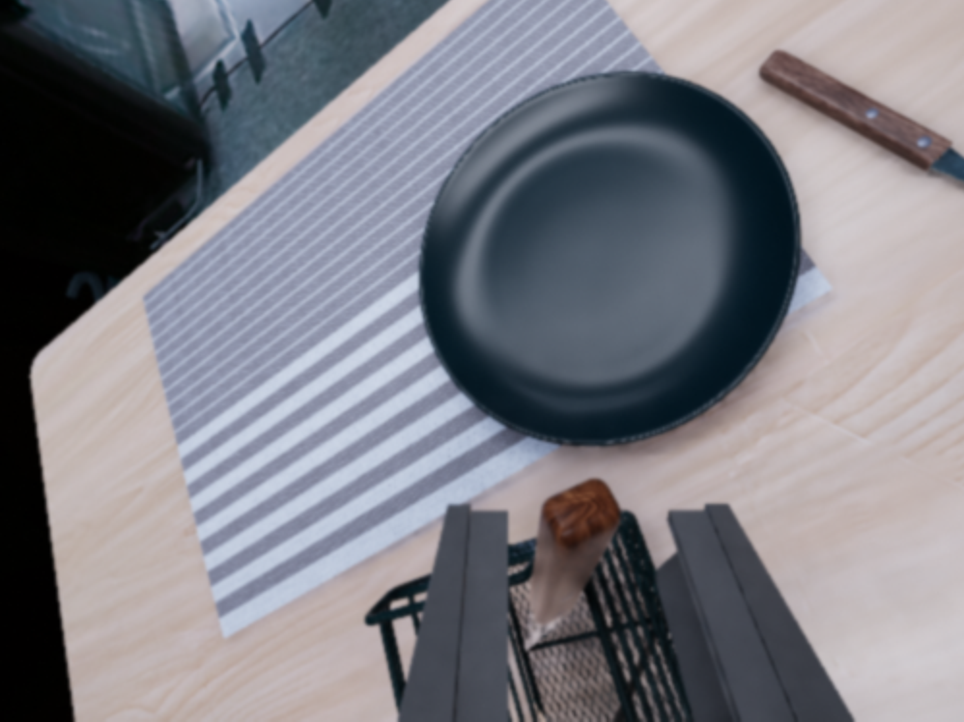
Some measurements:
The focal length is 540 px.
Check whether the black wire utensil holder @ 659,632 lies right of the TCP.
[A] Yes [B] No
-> A
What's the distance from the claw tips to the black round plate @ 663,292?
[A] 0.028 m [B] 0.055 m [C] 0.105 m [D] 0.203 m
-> D
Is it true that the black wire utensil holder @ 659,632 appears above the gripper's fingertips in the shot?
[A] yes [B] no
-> B
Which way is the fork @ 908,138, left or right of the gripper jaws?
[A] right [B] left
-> A
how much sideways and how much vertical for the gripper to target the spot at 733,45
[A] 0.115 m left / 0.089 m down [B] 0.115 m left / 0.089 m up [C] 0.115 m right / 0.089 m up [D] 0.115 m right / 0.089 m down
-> C
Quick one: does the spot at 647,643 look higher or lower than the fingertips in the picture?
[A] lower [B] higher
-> A
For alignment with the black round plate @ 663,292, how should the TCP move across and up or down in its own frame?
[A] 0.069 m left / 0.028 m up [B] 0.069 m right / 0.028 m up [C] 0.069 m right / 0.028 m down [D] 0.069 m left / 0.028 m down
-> C
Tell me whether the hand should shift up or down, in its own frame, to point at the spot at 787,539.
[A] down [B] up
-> A
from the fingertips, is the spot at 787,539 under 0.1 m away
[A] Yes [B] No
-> B
